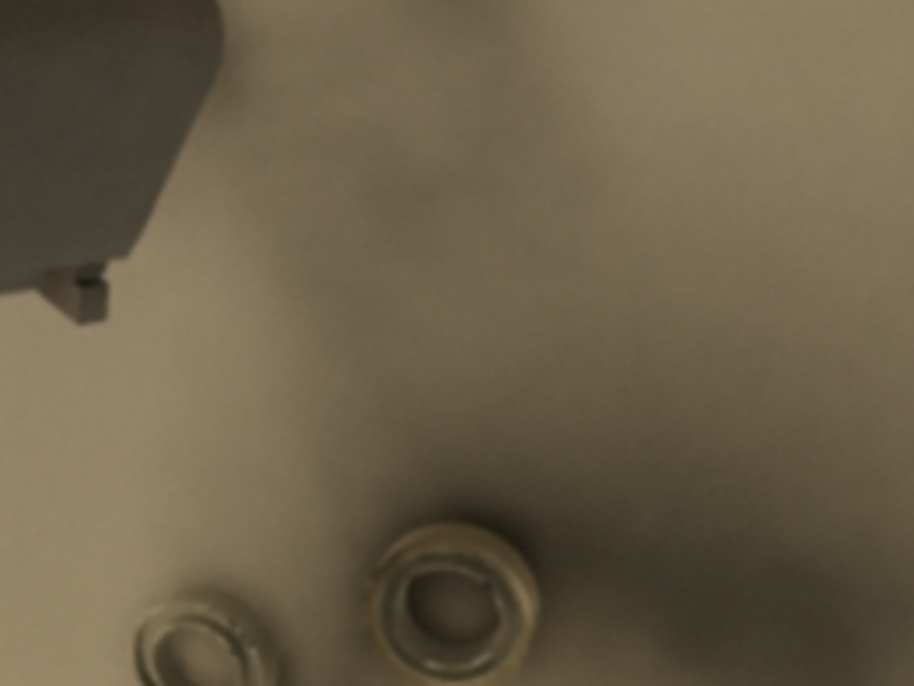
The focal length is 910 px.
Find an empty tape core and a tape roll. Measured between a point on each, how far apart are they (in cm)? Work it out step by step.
Empty tape core: pixel (250, 631), depth ≈ 22.6 cm
Tape roll: pixel (471, 540), depth ≈ 20.8 cm
Offset in the image plane ≈ 6.1 cm
Depth offset = 22.6 − 20.8 = 1.8 cm
Distance = √(offset in the image plane² + depth offset²) = √(6.1² + 1.8²) = 6.4 cm
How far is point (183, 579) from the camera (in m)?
0.236
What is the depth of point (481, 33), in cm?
18.7
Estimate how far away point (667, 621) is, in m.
0.216
